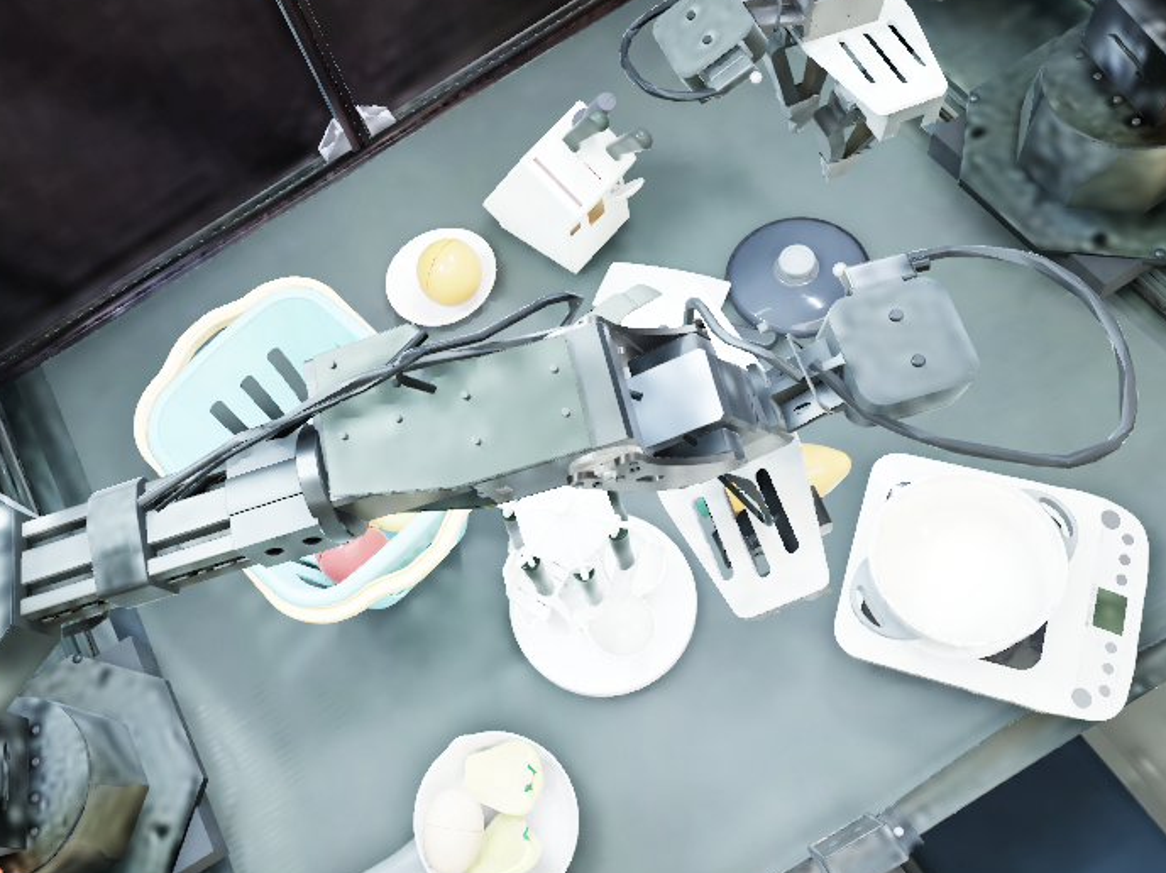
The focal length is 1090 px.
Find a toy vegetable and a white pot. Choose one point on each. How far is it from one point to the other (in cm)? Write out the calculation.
Toy vegetable: at (515, 779), depth ≈ 75.3 cm
White pot: at (968, 532), depth ≈ 74.5 cm
Offset across the image ≈ 35.5 cm
Depth offset = 75.3 − 74.5 = 0.8 cm
Straight-line distance = √(offset across the image² + depth offset²) = √(35.5² + 0.8²) = 35.5 cm
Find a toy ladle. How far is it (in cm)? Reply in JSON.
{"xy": [630, 628], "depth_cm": 77.6}
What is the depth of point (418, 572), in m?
0.730
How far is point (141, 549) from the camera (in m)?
0.410
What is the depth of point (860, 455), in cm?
82.5
